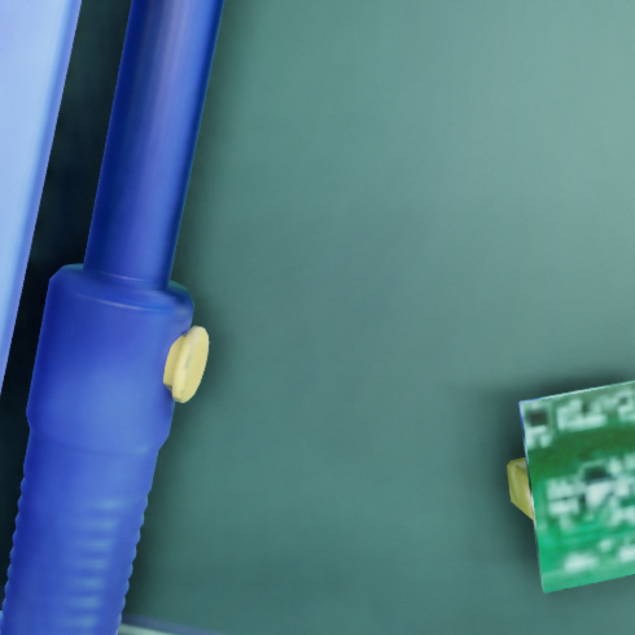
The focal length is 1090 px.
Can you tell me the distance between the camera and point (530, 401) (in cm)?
26.0

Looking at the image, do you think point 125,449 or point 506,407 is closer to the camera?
point 125,449

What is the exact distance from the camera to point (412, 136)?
0.883ft

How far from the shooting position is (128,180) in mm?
241

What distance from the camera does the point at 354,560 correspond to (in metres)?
0.29

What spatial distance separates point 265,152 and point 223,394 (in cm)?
6.3

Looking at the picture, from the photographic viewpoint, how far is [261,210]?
272 millimetres

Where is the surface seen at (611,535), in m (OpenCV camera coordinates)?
(0.072, 0.053, 0.268)

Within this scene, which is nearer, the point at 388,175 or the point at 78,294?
the point at 78,294

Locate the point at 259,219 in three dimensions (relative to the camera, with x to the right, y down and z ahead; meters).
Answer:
(-0.015, -0.025, 0.272)

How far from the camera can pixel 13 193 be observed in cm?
19.4

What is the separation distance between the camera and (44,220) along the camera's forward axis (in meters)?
0.27

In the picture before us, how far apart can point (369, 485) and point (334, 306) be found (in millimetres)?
48

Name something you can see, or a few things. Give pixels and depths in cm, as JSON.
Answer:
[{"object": "blue desoldering pump", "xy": [61, 578], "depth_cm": 25.4}, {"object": "circuit board", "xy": [600, 465], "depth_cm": 26.5}]

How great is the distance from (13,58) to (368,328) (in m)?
0.12

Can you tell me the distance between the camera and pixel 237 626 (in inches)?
11.39

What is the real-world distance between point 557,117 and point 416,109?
3.5 centimetres
